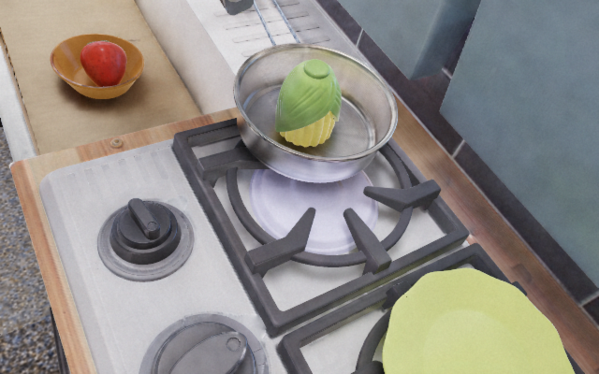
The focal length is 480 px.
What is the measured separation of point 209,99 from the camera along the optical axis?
43.6cm

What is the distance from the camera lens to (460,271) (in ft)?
0.794

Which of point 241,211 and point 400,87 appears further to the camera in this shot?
point 400,87

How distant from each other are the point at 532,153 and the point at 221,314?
0.185 meters

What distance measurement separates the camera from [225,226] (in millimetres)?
259

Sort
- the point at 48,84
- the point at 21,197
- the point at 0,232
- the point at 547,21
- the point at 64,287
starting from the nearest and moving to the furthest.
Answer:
the point at 547,21
the point at 64,287
the point at 21,197
the point at 48,84
the point at 0,232

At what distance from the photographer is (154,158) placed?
0.290 metres

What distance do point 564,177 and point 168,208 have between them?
0.208m

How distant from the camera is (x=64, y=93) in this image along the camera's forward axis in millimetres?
443

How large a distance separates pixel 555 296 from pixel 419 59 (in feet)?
0.568

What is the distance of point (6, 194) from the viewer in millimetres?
850

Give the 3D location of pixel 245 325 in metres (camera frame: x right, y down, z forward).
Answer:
(-0.027, 0.070, 0.239)

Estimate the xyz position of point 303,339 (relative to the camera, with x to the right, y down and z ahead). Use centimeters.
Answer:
(0.2, 7.4, 23.0)

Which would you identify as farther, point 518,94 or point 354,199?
point 354,199

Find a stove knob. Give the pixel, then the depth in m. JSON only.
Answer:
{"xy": [150, 245], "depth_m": 0.240}

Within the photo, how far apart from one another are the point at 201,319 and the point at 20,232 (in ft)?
2.366

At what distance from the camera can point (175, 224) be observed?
0.253 m

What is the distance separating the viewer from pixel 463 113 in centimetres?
29.1
